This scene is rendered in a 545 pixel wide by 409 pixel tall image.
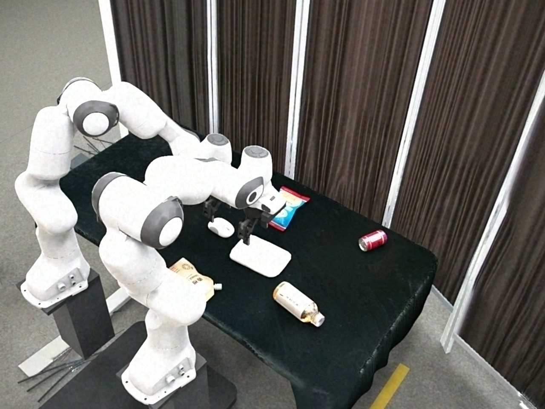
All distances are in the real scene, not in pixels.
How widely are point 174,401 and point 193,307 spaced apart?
1.452ft

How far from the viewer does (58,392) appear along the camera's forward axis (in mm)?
2296

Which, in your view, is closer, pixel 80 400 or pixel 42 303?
pixel 42 303

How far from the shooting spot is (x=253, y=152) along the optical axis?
5.320 ft

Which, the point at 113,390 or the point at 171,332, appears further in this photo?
the point at 113,390

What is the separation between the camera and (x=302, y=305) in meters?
1.859

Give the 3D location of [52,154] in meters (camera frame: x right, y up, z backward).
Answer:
(-0.602, 0.138, -1.624)

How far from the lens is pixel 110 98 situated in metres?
1.634

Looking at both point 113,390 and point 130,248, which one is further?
point 113,390

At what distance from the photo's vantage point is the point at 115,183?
1268mm

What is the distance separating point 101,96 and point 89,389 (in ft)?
4.115

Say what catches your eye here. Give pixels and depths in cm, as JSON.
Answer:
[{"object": "white flat pouch", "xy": [256, 259], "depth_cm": 205.4}, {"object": "drink bottle", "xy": [298, 299], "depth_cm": 187.4}, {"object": "red drink can", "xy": [372, 237], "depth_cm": 210.3}, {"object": "white computer mouse", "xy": [223, 231], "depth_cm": 213.8}]

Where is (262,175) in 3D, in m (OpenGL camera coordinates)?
(-0.029, 0.080, -1.626)

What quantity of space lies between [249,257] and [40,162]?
0.763 metres

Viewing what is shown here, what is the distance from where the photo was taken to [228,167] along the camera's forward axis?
63.70 inches

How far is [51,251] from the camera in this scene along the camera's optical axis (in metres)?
1.833

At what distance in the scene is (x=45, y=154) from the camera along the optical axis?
1.621 metres

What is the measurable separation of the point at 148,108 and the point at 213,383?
1184 mm
